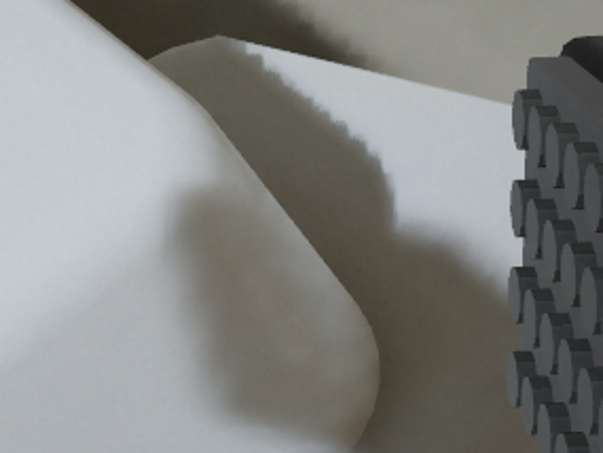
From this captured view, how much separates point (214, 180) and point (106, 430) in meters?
0.024

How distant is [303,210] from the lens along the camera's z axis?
21.4cm

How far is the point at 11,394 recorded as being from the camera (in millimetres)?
159

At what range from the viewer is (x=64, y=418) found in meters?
0.165

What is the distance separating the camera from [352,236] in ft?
0.692

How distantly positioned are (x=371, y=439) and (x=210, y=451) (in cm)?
2.2

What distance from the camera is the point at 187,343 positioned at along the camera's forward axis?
0.566 feet

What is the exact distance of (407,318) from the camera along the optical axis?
20.4 cm

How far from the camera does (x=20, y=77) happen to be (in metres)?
0.171

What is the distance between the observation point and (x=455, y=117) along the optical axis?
217 millimetres

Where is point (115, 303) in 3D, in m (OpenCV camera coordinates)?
(-0.016, 0.007, 0.164)

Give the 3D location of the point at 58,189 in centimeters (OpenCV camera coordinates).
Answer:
(-2.1, -0.3, 16.4)

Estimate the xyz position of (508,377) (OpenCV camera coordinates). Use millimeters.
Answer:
(11, 8, 108)

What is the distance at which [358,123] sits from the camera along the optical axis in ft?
0.718
